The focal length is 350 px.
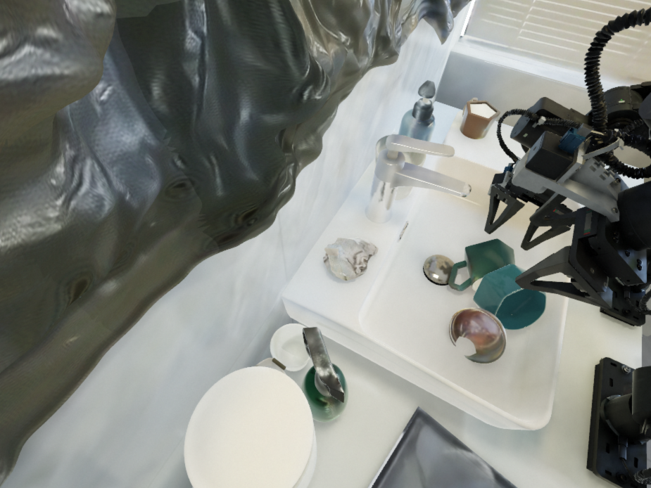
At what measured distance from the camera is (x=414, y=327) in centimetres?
63.0

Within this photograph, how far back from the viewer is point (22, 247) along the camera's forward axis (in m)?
0.126

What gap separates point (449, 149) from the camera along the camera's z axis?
52.2 centimetres

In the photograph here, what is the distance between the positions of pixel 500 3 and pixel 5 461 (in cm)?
129.9

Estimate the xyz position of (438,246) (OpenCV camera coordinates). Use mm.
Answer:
(242, 5, 739)

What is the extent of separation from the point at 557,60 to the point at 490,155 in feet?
1.226

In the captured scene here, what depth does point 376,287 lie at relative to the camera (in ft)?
2.061

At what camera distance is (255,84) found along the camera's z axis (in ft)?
0.724

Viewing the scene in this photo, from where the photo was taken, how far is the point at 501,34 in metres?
1.022

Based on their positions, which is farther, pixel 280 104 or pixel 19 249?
pixel 280 104

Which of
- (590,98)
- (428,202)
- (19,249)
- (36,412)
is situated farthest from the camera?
(428,202)

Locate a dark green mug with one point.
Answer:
[481,254]

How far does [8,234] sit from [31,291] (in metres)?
0.037

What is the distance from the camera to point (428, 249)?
0.733 meters

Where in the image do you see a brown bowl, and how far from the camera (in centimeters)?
[484,332], 60.4 centimeters

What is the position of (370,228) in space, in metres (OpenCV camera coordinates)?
(0.084, -0.028, 0.645)

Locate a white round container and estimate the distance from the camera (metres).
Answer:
(273,467), 0.341 metres

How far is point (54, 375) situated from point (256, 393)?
208 mm

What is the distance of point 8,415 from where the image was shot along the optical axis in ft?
0.621

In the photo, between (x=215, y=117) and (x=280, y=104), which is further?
(x=280, y=104)
